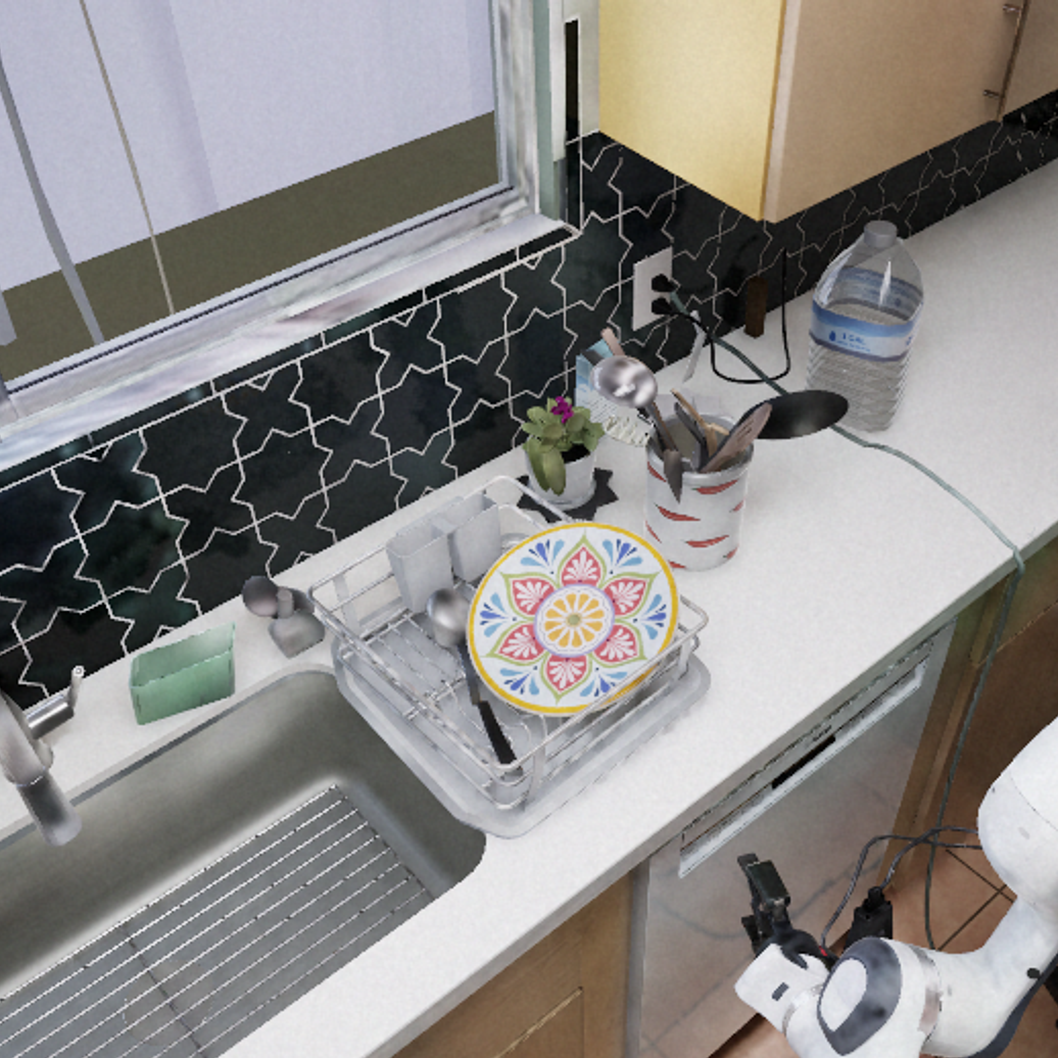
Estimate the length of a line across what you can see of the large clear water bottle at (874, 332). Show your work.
True size ~ 15.3 cm
Opposite edges: (811, 320), (915, 341)
Apparent size = sqrt((915 - 811)**2 + (341 - 320)**2) = 106 px
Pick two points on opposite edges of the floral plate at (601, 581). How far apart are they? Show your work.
True size ~ 26.4 cm
Opposite edges: (480, 677), (656, 547)
Apparent size = sqrt((656 - 480)**2 + (677 - 547)**2) = 219 px
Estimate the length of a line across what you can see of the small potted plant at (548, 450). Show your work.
True size ~ 11.0 cm
Opposite edges: (521, 446), (596, 458)
Apparent size = sqrt((596 - 521)**2 + (458 - 446)**2) = 76 px
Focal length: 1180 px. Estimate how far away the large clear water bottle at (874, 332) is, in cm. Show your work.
Depth = focal length * true size / apparent size = 1180 * 15.3 / 106 = 170.3 cm
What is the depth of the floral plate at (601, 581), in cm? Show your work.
Depth = focal length * true size / apparent size = 1180 * 26.4 / 219 = 142.2 cm
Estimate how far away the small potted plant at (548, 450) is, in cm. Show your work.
Depth = focal length * true size / apparent size = 1180 * 11.0 / 76 = 170.8 cm
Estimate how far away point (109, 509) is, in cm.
139.2
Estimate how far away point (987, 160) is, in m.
2.284
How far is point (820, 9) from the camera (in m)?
1.272
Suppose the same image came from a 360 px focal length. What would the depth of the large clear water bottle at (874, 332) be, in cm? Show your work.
Depth = focal length * true size / apparent size = 360 * 15.3 / 106 = 52.0 cm
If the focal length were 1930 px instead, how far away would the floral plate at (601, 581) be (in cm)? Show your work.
Depth = focal length * true size / apparent size = 1930 * 26.4 / 219 = 232.7 cm
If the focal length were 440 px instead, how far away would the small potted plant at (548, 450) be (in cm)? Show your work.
Depth = focal length * true size / apparent size = 440 * 11.0 / 76 = 63.7 cm
